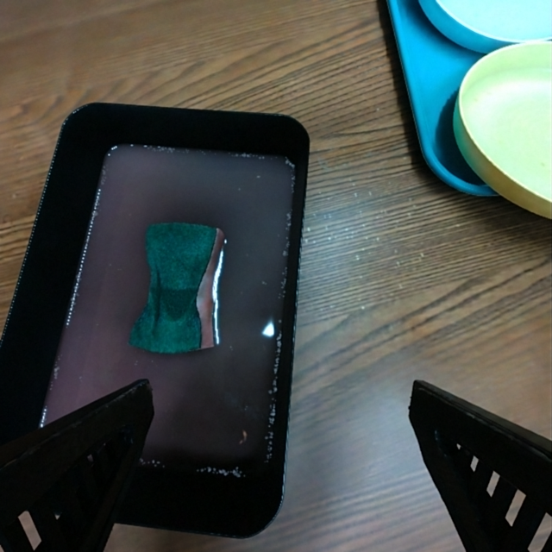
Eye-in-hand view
**The green sponge at column 197, row 257 is the target. How far do I shift sideways and vertically to align (cm)?**
left 5.8 and up 2.8

**Does the direction the gripper faces take it within 5cm of the surface at column 354, row 323? Return a boolean.**
false

**From the end effector's own viewpoint, up or down to point at the surface at column 410, row 118?**
up

**Forward gap along the approach axis between gripper tips and the green sponge at column 197, row 257 (cm)? Leave out the unit.**
9.7

**find the forward offset of the surface at column 410, row 118 from the fingertips along the tool axis
(in cm) Leave out the unit.**
18.6

